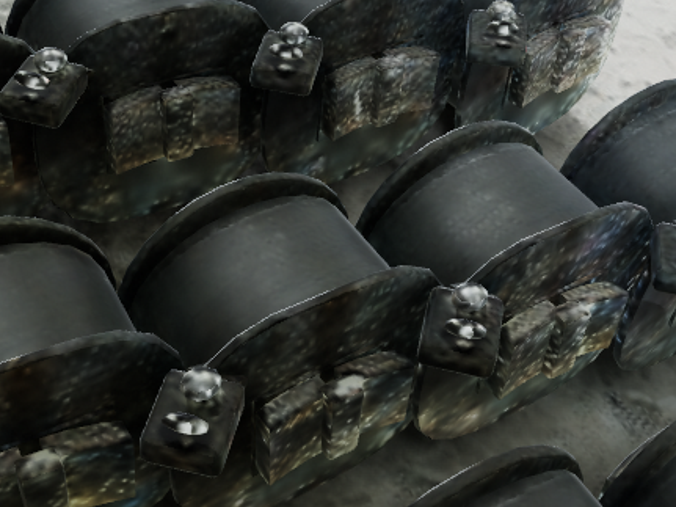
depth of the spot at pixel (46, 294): 0.109m
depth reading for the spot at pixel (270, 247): 0.118m
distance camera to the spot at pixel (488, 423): 0.143m
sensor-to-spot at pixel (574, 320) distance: 0.126m
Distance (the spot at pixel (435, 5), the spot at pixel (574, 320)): 0.053m
